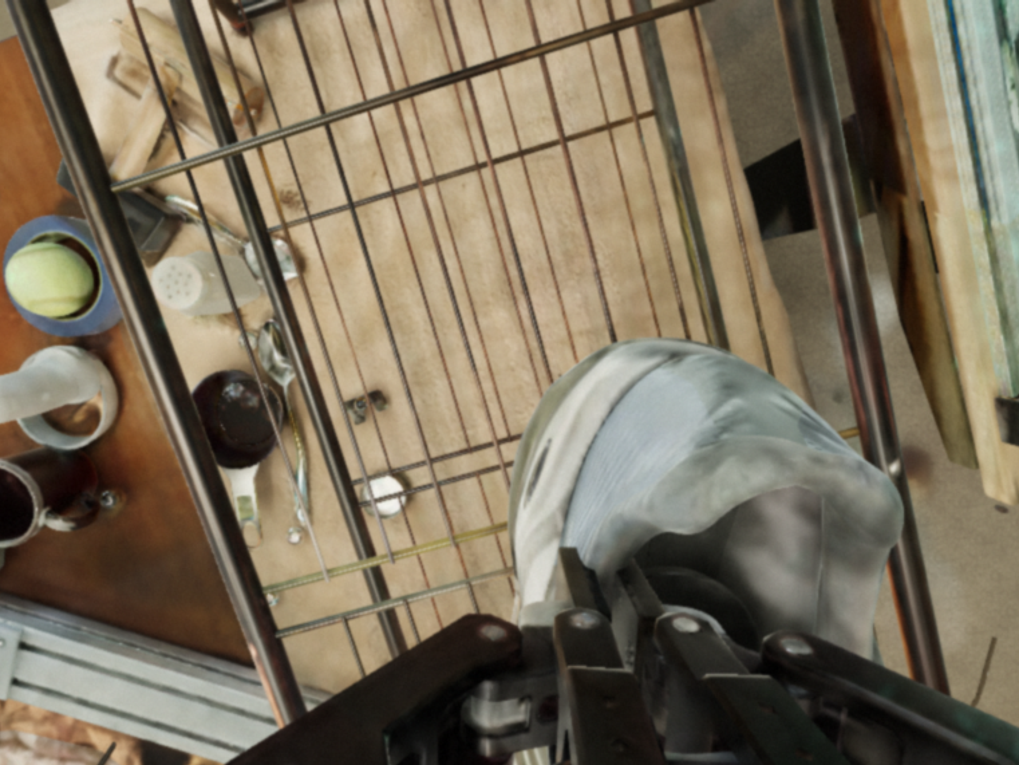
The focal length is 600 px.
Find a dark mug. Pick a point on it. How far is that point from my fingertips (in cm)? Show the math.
Where the fingertips would meet: pixel (590, 585), depth ≈ 16.3 cm
Dark mug: pixel (46, 482), depth ≈ 52.8 cm
Ahead = object depth - fingertip depth = 52.8 - 16.3 = 36.5 cm
Right of the fingertips ≈ -40.4 cm
Down from the fingertips ≈ 3.1 cm
Distance = sqrt(ahead^2 + right^2 + down^2) = sqrt(36.5^2 + (-40.4)^2 + 3.1^2) = 54.5 cm
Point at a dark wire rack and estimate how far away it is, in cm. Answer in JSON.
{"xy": [226, 545], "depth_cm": 26.5}
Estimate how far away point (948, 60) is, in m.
0.438
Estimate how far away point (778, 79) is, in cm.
124.3
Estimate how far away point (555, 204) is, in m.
0.547
